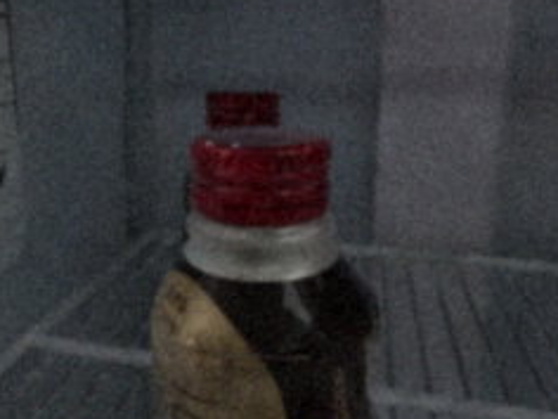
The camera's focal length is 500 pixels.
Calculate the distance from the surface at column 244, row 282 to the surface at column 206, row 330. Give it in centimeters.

1.4

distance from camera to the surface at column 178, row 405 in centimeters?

13.0

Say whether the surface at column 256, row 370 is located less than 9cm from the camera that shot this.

nope

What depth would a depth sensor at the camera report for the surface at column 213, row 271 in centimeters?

12.5

